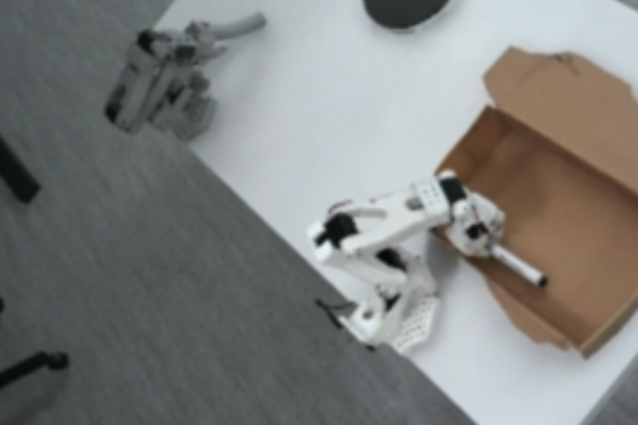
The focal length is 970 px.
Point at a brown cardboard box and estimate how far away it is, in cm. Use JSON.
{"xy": [547, 131], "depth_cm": 123.0}
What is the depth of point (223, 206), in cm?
256.9
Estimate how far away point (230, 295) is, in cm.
244.5
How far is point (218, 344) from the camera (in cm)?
240.7
